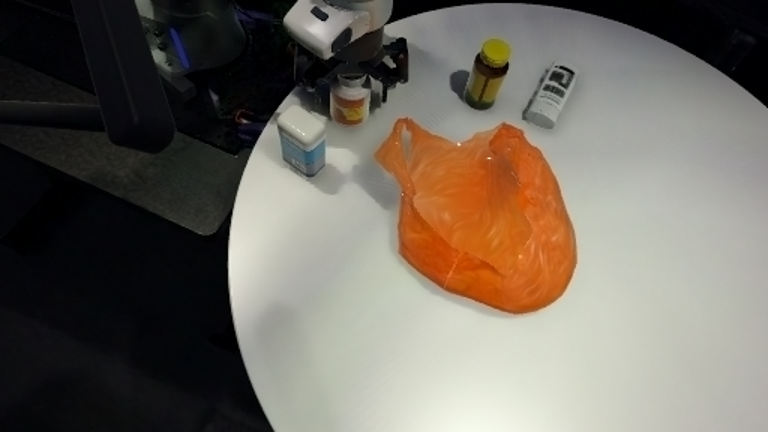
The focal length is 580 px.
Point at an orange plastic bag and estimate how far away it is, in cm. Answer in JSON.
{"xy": [525, 234], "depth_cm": 79.0}
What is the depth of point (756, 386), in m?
0.719
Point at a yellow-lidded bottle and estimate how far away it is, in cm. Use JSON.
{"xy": [477, 95], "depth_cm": 85.4}
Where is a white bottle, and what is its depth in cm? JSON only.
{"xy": [342, 105], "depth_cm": 80.3}
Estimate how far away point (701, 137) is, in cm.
90.0
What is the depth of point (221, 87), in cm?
98.6
